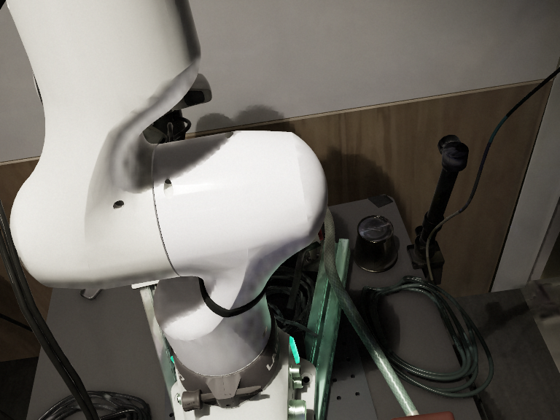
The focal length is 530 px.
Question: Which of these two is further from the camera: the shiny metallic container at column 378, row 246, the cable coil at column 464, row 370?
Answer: The shiny metallic container.

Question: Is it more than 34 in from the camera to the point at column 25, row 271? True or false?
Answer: True.

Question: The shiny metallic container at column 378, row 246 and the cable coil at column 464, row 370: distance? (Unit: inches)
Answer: 8.4 in.

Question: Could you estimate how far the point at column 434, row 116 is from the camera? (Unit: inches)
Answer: 49.7 in.

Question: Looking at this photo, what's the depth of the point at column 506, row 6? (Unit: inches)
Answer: 42.1 in.

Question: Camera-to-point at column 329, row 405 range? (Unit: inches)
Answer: 27.6 in.

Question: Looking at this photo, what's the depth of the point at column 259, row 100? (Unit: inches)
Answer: 46.6 in.

